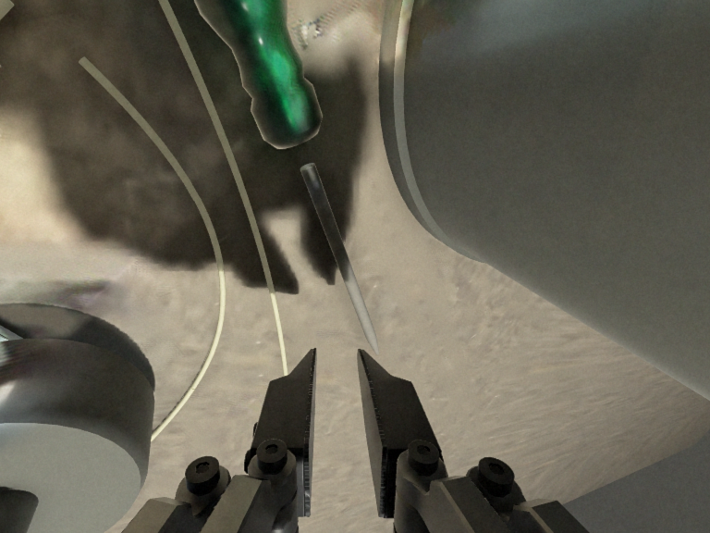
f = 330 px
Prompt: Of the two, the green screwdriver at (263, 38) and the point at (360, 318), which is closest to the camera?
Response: the green screwdriver at (263, 38)

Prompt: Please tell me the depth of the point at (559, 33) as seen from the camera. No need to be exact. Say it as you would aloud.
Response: seven centimetres

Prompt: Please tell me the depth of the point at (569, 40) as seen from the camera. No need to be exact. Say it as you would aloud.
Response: seven centimetres

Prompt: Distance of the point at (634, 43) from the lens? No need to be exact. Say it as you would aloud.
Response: six centimetres

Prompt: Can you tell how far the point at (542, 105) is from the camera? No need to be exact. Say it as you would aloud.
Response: eight centimetres

